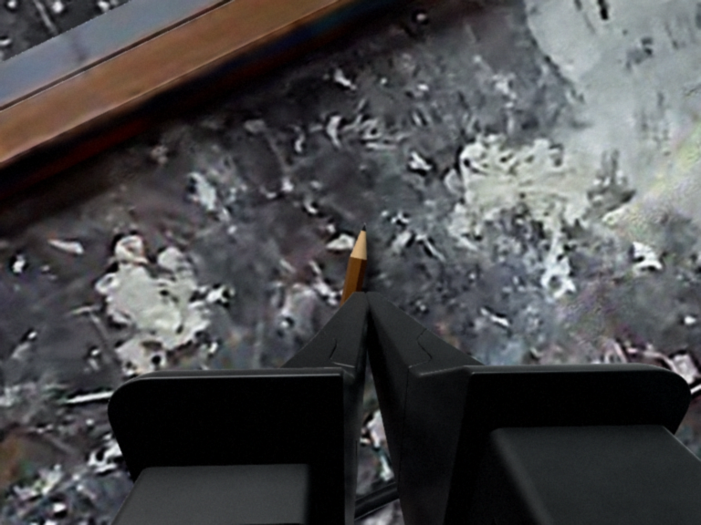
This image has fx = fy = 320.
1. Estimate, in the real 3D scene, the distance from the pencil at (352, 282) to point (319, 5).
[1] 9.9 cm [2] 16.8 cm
1
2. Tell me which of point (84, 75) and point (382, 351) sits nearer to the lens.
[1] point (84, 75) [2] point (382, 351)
2
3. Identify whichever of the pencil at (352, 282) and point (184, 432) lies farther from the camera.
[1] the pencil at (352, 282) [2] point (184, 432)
1
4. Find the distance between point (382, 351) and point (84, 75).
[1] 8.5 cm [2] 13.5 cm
2
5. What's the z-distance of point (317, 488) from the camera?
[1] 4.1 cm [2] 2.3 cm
1
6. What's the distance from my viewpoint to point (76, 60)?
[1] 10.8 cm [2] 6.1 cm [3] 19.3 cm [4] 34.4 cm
1
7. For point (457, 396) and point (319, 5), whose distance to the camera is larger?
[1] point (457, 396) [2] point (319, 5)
2
